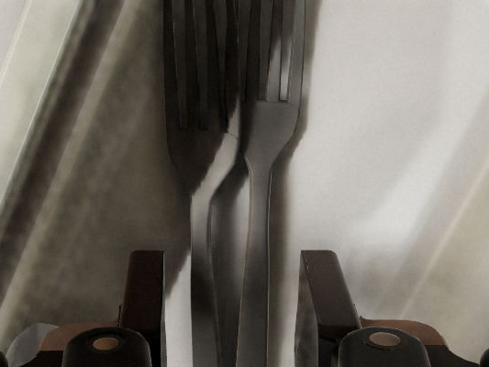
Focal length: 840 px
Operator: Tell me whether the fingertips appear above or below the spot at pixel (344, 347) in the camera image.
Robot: The fingertips appear above the spot at pixel (344, 347) in the camera image.
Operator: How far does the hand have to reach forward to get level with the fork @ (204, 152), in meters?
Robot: 0.008 m from the fingertips.
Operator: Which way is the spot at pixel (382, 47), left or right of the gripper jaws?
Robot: For the spot at pixel (382, 47), it's right.
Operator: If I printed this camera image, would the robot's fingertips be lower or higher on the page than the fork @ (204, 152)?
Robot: The robot's fingertips are lower in the camera image.
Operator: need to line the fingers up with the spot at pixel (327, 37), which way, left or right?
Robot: Right!
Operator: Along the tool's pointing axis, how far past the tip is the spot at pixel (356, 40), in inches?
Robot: Roughly 0.5 in ahead of the tips.
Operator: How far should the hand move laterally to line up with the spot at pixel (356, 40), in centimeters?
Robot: Roughly 2.2 cm to the right for the spot at pixel (356, 40).
